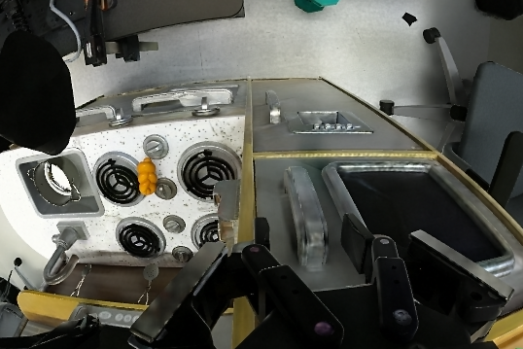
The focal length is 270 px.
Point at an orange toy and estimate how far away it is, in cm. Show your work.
Pixel: (149, 175)
Endpoints: (145, 157), (149, 195)
Apparent size = sqrt((149 - 145)**2 + (195 - 157)**2) = 38 px
Real size ~ 7.7 cm
Depth = focal length * real size / apparent size = 270 * 7.7 / 38 = 54.7 cm
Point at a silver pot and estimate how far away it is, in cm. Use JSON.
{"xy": [61, 186], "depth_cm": 63.2}
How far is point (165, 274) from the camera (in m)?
0.668
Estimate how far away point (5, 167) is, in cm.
52.4
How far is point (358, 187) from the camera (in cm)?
24.7
